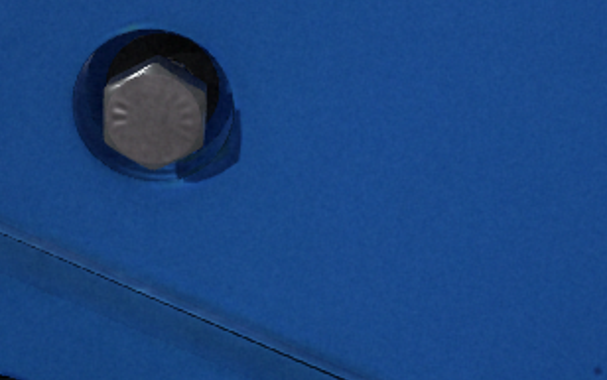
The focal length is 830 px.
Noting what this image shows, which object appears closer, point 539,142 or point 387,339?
point 539,142

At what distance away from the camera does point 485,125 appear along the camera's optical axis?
0.698 ft

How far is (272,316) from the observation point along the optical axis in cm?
23.1

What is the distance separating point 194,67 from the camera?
8.42 inches

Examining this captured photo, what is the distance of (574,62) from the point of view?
0.680ft

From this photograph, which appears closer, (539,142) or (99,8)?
(99,8)

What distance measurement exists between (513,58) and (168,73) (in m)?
0.085

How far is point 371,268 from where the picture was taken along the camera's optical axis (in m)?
0.227

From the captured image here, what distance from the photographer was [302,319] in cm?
23.2

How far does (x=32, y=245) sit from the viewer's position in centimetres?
22.6

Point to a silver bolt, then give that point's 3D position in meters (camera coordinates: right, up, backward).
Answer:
(168, 121), at (-0.032, 0.016, -0.195)

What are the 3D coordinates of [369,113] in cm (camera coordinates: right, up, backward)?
(1.7, 2.0, -20.9)

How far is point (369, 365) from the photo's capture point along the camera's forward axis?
0.239 meters

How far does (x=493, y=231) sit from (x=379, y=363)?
0.162 feet

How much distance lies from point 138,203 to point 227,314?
0.040m

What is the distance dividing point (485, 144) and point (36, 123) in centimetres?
11.4

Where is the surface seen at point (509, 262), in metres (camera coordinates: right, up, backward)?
(0.055, -0.019, -0.229)

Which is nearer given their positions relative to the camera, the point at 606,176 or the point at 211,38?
the point at 211,38
